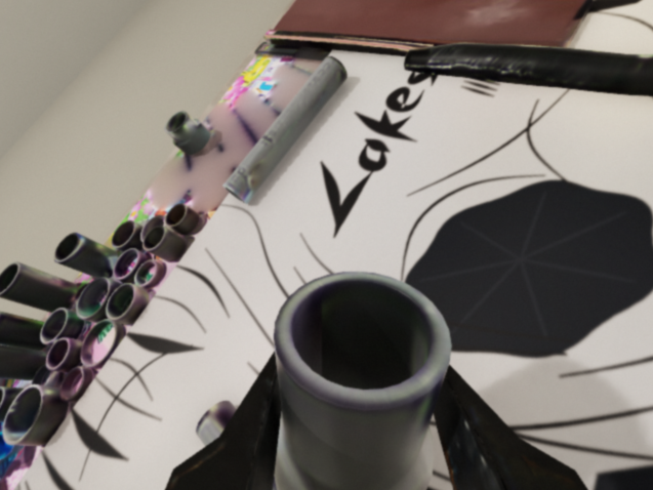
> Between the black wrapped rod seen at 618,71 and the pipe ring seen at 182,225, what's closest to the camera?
the black wrapped rod
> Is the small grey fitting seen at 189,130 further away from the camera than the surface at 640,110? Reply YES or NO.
YES
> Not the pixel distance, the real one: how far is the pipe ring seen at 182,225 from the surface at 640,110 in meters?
0.276 metres
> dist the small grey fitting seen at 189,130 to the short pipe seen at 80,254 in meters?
0.129 metres
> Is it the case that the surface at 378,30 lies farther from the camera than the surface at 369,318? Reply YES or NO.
YES
